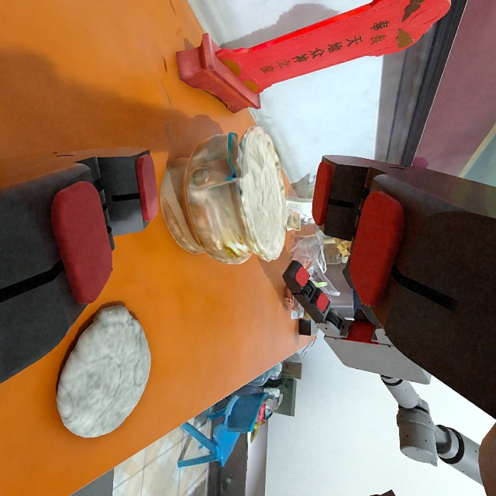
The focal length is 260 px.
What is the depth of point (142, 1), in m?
0.290
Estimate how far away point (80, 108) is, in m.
0.216
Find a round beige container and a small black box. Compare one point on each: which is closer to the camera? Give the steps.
Round beige container: pixel (239, 191), depth: about 24.5 cm
Small black box: pixel (306, 325), depth: about 89.4 cm
Depths: 24.5 < 89.4
Closer: round beige container
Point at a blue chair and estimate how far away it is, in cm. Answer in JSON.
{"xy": [235, 410], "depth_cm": 145.1}
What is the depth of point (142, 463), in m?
1.237
